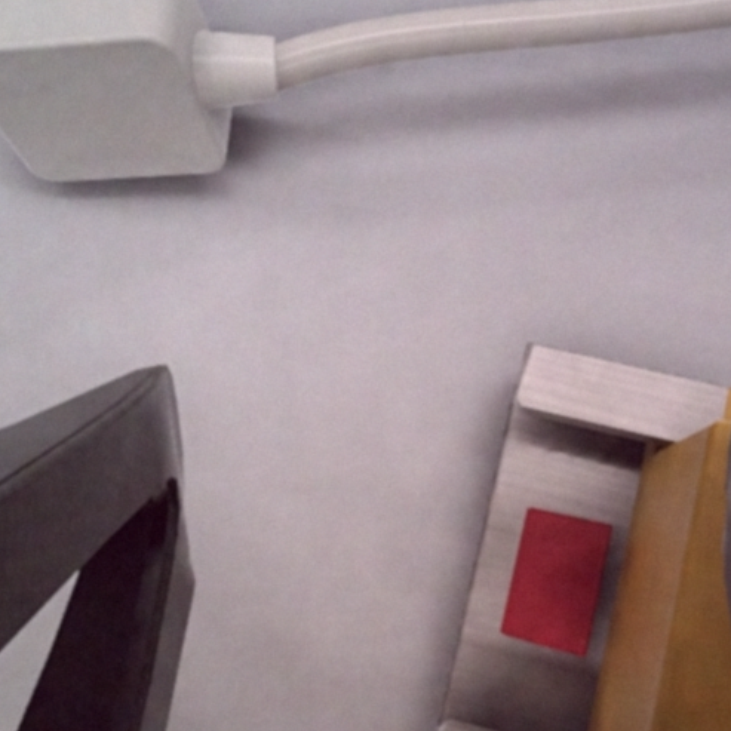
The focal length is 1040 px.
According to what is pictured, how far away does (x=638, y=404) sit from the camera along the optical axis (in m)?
0.147

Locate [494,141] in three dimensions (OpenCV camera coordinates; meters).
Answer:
(0.023, -0.040, 0.184)

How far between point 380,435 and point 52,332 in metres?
0.061

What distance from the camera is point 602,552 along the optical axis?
6.13 inches

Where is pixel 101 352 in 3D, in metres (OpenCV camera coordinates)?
(-0.046, -0.002, 0.182)

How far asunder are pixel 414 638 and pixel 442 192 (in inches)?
3.01

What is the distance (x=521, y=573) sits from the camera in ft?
0.524

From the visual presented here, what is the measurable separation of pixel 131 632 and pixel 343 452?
0.286 ft

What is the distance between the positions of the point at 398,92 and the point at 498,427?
63 millimetres

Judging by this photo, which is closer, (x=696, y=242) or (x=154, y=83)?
(x=154, y=83)

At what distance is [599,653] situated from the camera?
157 mm

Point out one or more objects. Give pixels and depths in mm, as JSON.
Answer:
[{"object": "white power cord", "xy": [725, 2], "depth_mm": 159}, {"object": "white plug", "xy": [85, 49], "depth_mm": 151}]

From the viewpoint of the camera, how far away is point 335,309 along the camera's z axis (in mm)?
180

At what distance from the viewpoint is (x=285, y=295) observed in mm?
182

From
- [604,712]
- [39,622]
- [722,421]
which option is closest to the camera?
[722,421]

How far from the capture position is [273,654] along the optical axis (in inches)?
6.70

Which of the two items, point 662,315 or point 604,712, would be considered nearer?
point 604,712

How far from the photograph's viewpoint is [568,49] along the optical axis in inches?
7.32
